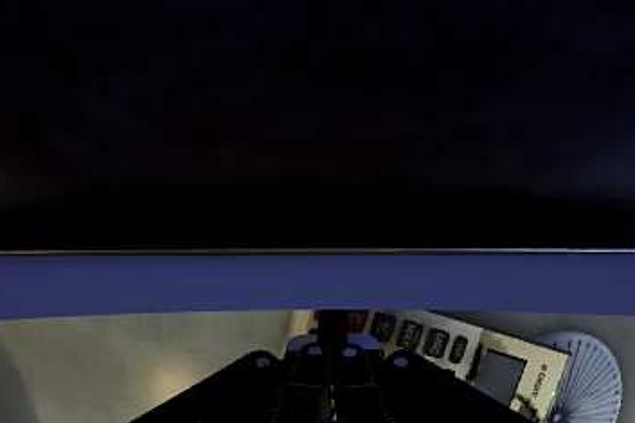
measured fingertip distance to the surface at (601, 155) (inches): 16.5
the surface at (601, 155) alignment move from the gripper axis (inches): right by 13.0 and up by 1.8
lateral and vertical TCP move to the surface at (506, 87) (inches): right by 4.9 and up by 4.2
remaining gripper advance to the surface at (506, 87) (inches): 4.7
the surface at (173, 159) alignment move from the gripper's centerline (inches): left by 8.1 and up by 0.7
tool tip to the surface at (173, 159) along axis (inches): 12.3
